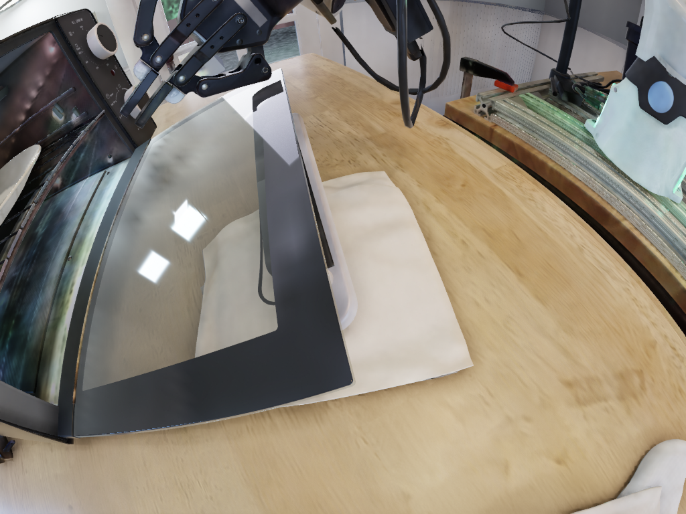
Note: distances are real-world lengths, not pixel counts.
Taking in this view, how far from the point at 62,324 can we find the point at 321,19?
1643 millimetres

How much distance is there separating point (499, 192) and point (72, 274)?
0.343m

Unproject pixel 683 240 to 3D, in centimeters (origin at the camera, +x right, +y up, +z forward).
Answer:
(40.2, 1.9, 19.9)

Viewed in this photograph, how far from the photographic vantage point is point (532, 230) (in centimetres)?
19.4

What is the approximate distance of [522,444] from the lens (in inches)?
4.49

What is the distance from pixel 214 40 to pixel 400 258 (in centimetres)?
19.2

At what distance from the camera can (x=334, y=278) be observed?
0.470ft

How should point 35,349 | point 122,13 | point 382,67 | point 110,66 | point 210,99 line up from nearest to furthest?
point 35,349 → point 110,66 → point 210,99 → point 122,13 → point 382,67

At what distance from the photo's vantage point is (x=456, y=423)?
0.126 meters

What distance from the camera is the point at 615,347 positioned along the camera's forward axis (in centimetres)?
13.3

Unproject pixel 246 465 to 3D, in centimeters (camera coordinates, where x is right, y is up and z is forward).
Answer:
(-4.7, -10.2, 12.1)

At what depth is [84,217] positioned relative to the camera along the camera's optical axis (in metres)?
0.210

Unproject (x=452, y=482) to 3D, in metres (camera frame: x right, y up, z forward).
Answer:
(0.051, -0.105, 0.109)

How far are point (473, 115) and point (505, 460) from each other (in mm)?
476

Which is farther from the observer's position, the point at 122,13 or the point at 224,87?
the point at 122,13

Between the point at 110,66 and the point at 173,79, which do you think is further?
the point at 110,66

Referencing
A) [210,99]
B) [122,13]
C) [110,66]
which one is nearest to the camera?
[110,66]

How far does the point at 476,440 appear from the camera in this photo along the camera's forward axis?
0.120 meters

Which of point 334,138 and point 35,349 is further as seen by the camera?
point 334,138

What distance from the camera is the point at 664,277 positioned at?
0.232 m

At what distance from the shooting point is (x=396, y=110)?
1.023 feet

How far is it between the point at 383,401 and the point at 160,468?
0.128 meters

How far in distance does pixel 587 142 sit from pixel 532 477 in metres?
0.454
